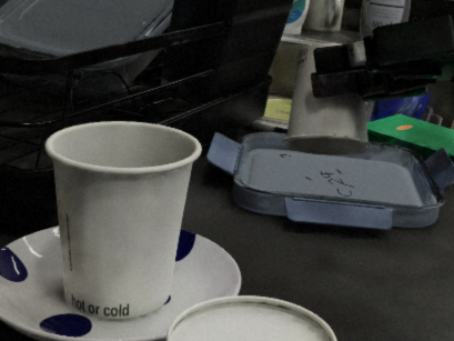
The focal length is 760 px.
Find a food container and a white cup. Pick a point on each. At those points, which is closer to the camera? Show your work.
Food container: at (360, 179), depth ~ 67.5 cm
White cup: at (118, 179), depth ~ 37.0 cm
Depths: 37.0 < 67.5
Closer: white cup
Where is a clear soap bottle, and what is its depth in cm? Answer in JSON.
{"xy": [390, 7], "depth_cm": 134.7}
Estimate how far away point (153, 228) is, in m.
0.390
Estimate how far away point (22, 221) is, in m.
0.498
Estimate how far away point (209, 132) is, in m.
0.687
